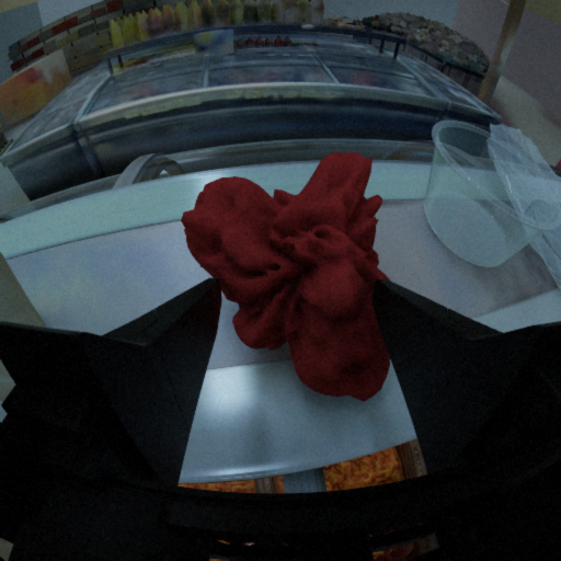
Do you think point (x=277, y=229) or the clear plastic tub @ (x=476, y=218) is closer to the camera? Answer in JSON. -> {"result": "point (x=277, y=229)"}
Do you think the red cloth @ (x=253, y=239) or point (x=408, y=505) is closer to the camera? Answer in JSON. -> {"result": "point (x=408, y=505)"}
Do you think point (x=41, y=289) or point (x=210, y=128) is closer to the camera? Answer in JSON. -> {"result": "point (x=41, y=289)"}
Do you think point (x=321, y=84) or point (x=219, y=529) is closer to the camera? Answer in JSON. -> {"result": "point (x=219, y=529)"}
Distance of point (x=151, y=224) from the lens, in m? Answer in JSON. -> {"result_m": 0.23}
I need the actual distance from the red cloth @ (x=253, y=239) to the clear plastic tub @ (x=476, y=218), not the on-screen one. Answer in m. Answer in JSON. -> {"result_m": 0.17}
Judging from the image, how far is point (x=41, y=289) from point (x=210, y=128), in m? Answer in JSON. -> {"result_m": 1.66}
